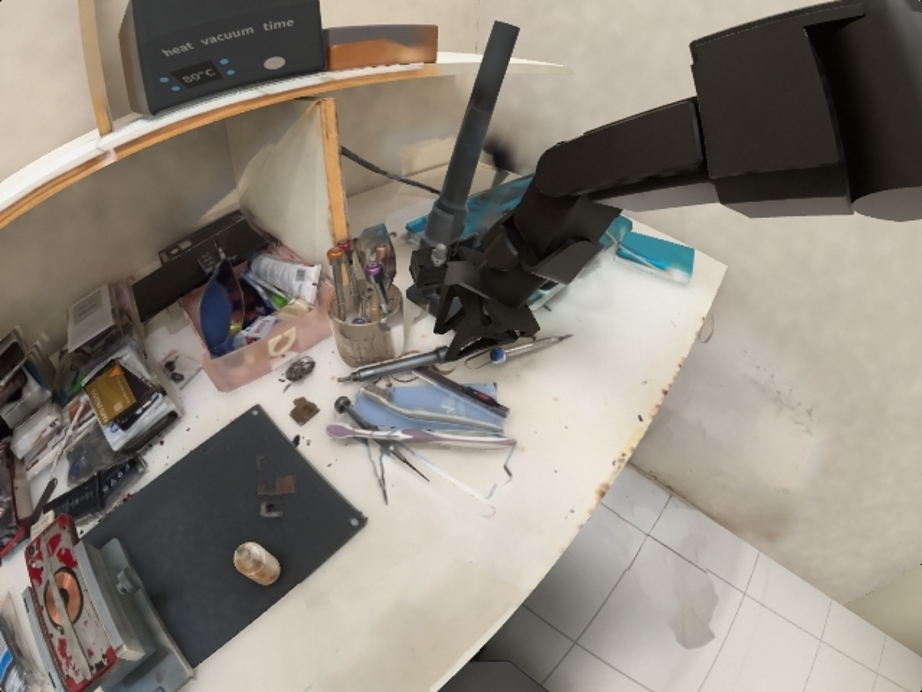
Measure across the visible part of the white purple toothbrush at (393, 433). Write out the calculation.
True span ≈ 18.8 cm
Edges: (324, 428), (516, 444)
Span in the image = √((516 − 324)² + (444 − 428)²) = 193 px
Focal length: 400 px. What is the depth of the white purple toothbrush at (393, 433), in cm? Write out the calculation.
Depth = focal length × true span / span in the image = 400 × 18.8 / 193 = 39.0 cm
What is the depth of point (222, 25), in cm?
21.8
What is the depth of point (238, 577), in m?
0.263
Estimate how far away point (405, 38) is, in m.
0.349
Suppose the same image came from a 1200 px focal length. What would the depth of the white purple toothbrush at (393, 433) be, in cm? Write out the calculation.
Depth = focal length × true span / span in the image = 1200 × 18.8 / 193 = 116.9 cm
